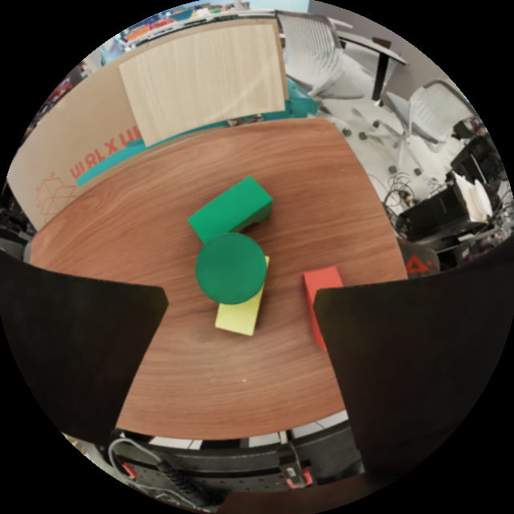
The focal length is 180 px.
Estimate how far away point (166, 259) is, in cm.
15.0
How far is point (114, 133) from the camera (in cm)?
16.7
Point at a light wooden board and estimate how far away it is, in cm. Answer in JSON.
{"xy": [194, 82], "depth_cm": 15.2}
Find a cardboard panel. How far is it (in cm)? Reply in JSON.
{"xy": [98, 130], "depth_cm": 15.0}
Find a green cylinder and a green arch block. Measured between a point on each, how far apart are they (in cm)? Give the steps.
Green cylinder: pixel (239, 262), depth ≈ 7.2 cm
Green arch block: pixel (252, 198), depth ≈ 12.9 cm
Gap in the image plane ≈ 4.5 cm
Depth gap = 12.9 - 7.2 = 5.7 cm
Total distance = √(gap in the image plane² + depth gap²) = √(4.5² + 5.7²) = 7.3 cm
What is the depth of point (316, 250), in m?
0.151
